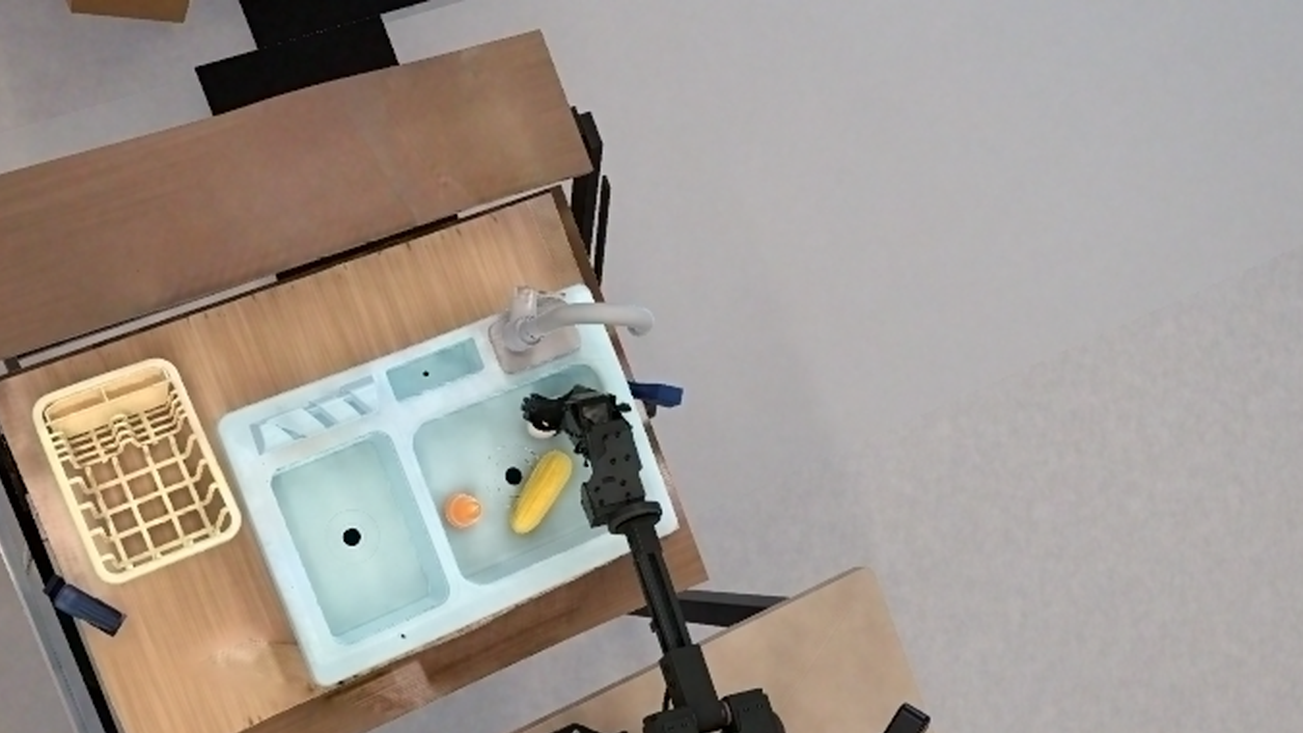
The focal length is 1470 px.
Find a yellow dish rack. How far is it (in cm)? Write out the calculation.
Location: (147, 392)
Opposite edges: (98, 376), (175, 562)
Apparent span = sqrt((175 - 98)^2 + (562 - 376)^2) = 201 px
Actual span: about 18.4 cm
Distance from the camera = focal length * actual span / apparent span = 1470 * 18.4 / 201 = 134.6 cm
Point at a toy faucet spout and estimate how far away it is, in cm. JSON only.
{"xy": [560, 317], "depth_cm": 126.6}
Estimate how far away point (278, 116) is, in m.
1.354
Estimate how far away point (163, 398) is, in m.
1.359
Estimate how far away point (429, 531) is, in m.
1.368
